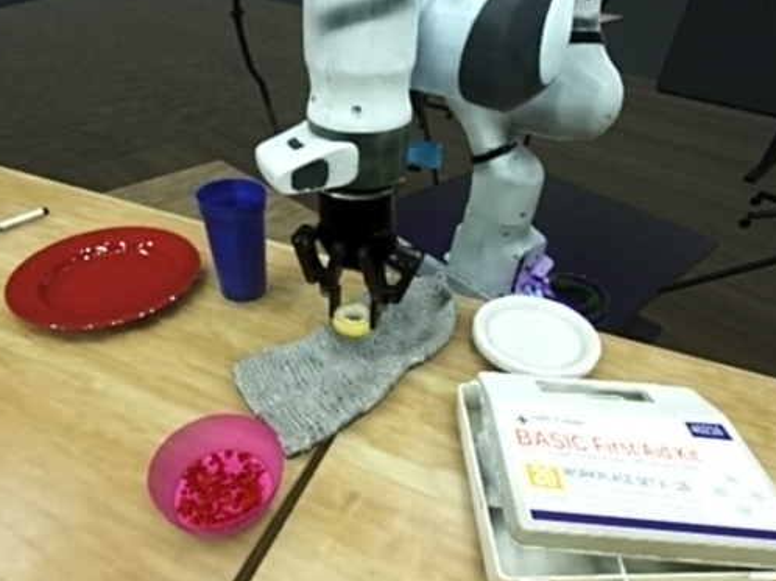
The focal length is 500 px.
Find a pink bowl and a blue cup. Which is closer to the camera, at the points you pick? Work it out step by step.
Pink bowl: at (176, 450), depth: about 48.0 cm
Blue cup: at (234, 215), depth: about 60.7 cm
Compare the depths: 48.0 < 60.7
Closer: pink bowl
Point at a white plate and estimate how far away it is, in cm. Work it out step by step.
Pixel: (519, 343)
Edge pixels: (472, 331), (599, 341)
Span in the image = sqrt((599 - 472)^2 + (341 - 331)^2) = 127 px
Actual span: about 15.5 cm
Depth = focal length * actual span / span in the image = 500 * 15.5 / 127 = 61.0 cm
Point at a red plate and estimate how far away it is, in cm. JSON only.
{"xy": [102, 292], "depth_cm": 70.9}
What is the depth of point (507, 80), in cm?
38.4
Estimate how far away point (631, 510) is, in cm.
38.9
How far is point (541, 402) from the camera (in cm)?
48.2
